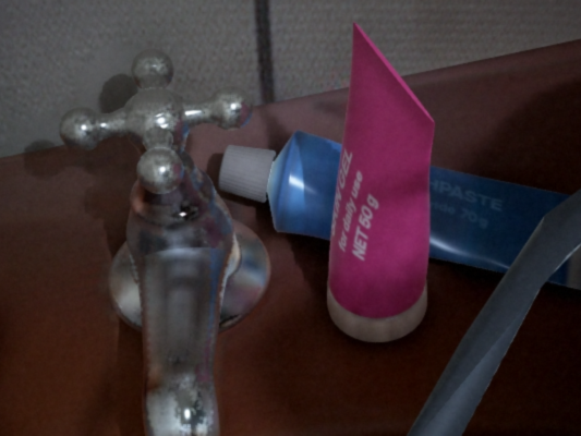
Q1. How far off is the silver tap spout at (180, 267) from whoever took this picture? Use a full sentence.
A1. Seen from the camera, the silver tap spout at (180, 267) lies at a depth of 38.6cm.

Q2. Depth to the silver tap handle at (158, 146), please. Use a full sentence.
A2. The distance between the camera and the silver tap handle at (158, 146) comes out to 36.1cm.

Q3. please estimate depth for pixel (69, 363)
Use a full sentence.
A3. In this image, the depth of pixel (69, 363) is roughly 40.5cm.

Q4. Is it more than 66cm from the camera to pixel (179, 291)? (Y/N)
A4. N

